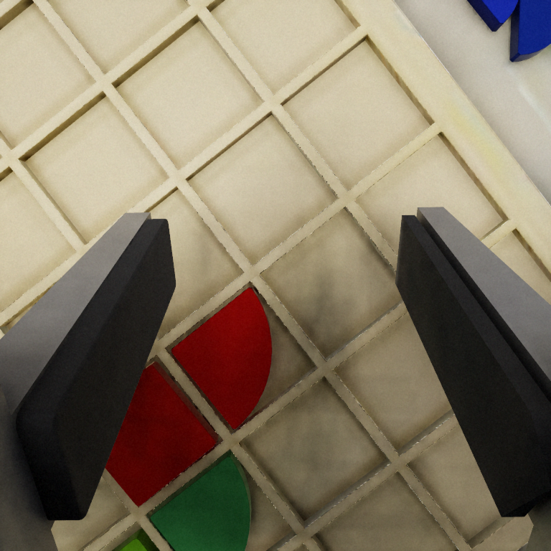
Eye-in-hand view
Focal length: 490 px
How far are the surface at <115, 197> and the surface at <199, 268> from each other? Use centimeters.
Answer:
2.7 cm.
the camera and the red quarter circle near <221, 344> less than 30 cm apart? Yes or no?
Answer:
Yes.
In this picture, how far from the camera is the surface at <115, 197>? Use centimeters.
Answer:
12.2 cm.
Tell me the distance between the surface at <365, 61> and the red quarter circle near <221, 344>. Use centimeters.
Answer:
7.7 cm.
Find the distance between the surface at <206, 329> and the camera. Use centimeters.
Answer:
11.8 cm.
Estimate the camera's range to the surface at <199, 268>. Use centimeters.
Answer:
12.2 cm.
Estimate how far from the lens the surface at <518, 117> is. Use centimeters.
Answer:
12.4 cm.
